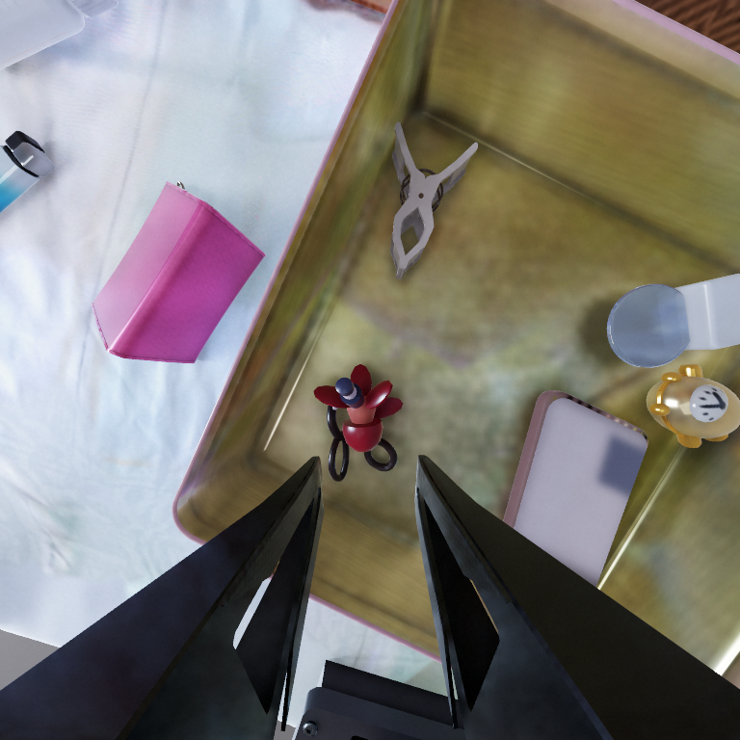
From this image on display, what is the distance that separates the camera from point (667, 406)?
141 millimetres

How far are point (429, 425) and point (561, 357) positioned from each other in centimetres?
10.6

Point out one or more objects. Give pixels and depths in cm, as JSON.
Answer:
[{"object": "pink wallet", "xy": [169, 280], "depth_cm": 11.9}, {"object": "grey plastic clip", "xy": [412, 216], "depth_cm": 15.2}]

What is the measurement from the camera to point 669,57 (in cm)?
9.2

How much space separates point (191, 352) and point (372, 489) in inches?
6.43

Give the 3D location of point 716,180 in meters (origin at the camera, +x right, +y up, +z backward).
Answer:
(0.185, 0.101, -0.119)

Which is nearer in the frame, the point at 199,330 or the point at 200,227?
the point at 200,227

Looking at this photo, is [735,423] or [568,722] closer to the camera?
[568,722]

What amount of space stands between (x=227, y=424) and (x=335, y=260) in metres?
0.12

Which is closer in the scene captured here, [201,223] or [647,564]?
[201,223]

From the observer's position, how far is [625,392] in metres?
0.16

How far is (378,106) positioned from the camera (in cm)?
11.2

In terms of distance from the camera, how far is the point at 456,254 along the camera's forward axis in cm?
15.7

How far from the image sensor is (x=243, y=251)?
0.14m

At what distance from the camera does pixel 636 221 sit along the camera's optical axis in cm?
15.4

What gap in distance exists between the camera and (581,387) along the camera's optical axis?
162 millimetres

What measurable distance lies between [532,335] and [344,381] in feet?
0.46

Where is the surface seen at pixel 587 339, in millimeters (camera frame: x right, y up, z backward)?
(156, 22, -160)
